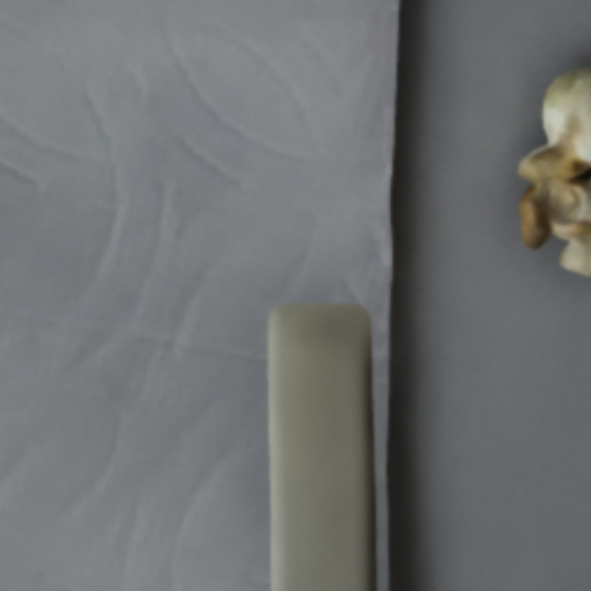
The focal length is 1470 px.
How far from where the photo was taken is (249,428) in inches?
7.71

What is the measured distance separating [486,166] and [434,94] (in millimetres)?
12

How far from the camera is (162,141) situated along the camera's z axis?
0.190 metres

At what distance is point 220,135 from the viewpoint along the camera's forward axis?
0.191 metres

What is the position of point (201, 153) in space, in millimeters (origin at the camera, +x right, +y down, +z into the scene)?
(-12, -18, 191)

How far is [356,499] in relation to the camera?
14.8 cm

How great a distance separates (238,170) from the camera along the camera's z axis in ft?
0.629

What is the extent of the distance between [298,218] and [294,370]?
4.8cm

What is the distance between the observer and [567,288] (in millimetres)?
201

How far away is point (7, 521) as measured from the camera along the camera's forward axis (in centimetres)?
19.4

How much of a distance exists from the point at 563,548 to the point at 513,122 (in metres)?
0.059

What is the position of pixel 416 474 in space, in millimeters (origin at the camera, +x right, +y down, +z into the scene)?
(16, 24, 202)

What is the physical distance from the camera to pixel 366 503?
14.8 centimetres

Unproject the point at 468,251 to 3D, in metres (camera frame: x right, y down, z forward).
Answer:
(0.023, -0.006, 0.199)

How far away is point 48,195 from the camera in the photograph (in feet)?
0.621
